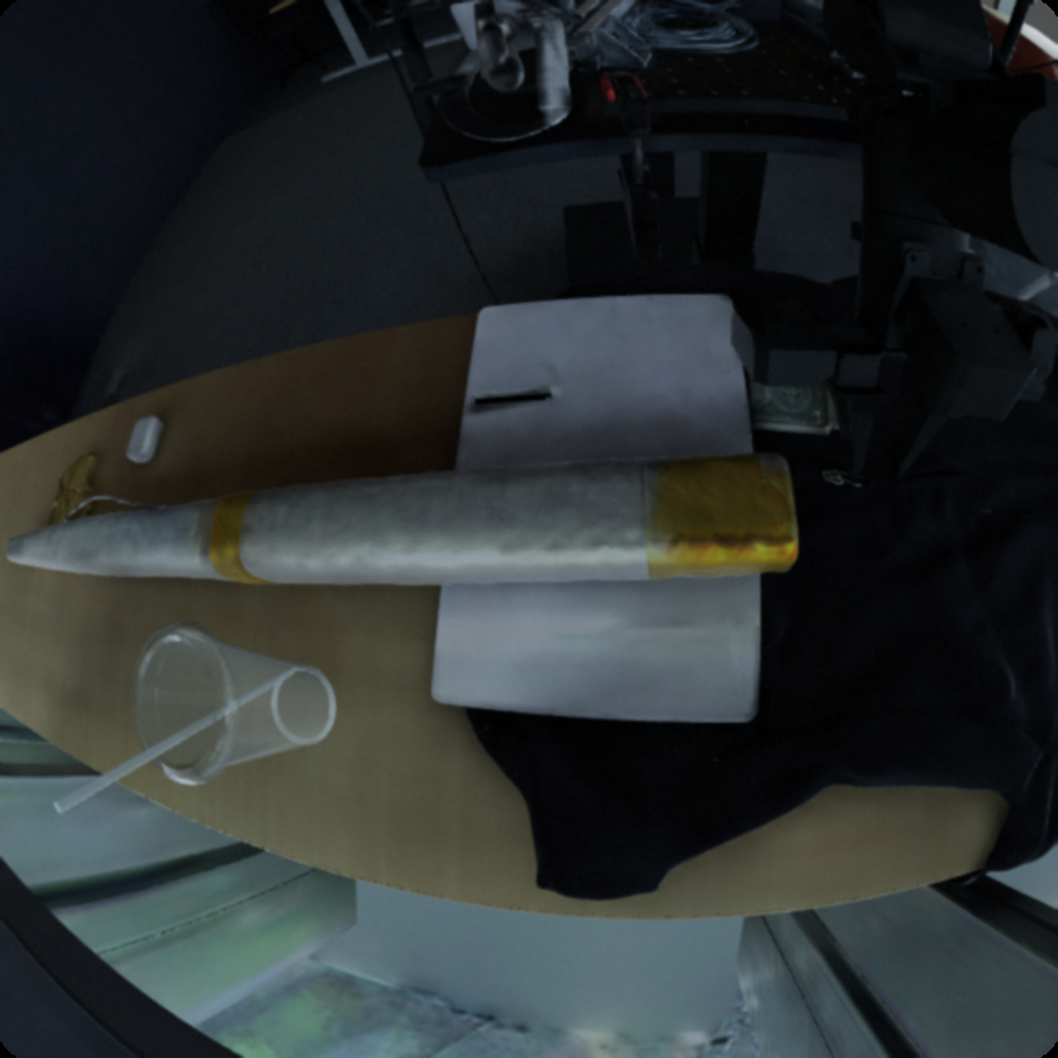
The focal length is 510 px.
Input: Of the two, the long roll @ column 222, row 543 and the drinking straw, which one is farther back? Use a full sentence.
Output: Of the long roll @ column 222, row 543 and the drinking straw, the one with the larger depth is the long roll.
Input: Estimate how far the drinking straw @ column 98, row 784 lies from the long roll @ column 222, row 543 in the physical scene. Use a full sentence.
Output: The segment joining the long roll @ column 222, row 543 and the drinking straw @ column 98, row 784 has a length of 19.3 centimetres.
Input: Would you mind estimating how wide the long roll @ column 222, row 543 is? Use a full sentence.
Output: To fit around the long roll @ column 222, row 543, the fingers should spread 6.6 centimetres.
